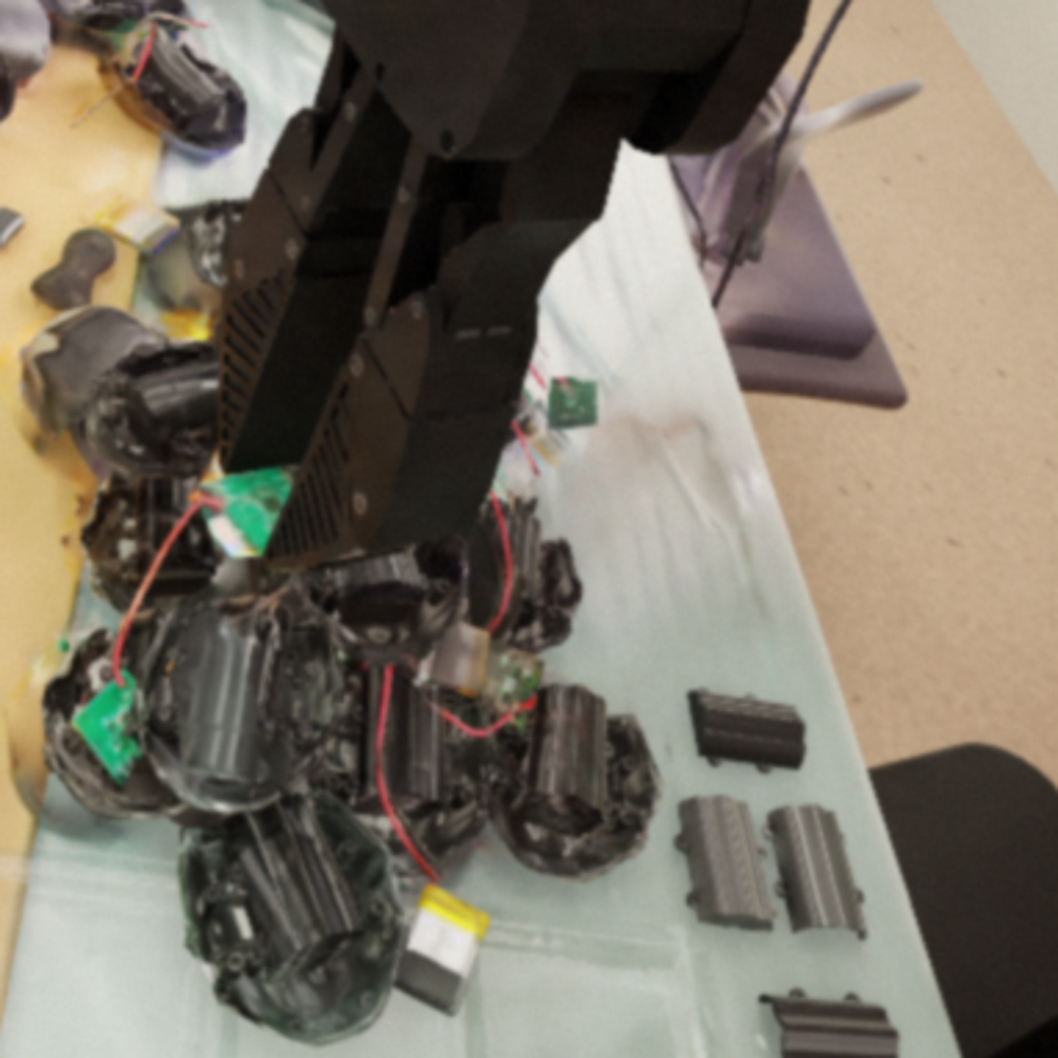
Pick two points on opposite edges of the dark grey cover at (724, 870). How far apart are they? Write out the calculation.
Real span ~ 3.8 cm
Edge pixels: (708, 797), (738, 927)
Span in the image = sqrt((738 - 708)**2 + (927 - 797)**2) = 133 px
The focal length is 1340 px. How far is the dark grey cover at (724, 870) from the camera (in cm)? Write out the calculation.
Depth = focal length * real span / span in the image = 1340 * 3.8 / 133 = 38.3 cm
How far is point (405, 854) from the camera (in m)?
0.376
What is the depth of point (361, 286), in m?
0.291
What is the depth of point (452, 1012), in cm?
34.7
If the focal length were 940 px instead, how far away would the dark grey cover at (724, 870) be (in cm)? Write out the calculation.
Depth = focal length * real span / span in the image = 940 * 3.8 / 133 = 26.9 cm
